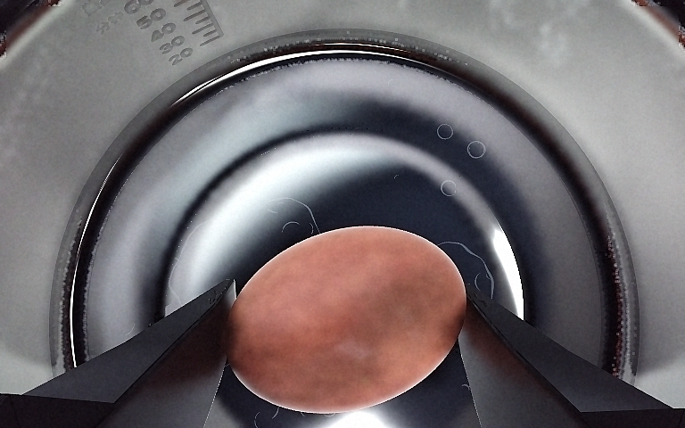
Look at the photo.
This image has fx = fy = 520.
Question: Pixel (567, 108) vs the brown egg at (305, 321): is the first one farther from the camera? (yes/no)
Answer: yes

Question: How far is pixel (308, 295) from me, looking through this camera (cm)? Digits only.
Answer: 10.7

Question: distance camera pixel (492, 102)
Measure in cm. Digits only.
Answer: 18.9

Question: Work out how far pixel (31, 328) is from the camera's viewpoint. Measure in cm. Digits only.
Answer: 16.4

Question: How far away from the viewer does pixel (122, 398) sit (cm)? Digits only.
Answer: 8.0

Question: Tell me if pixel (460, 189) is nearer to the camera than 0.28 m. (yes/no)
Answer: yes

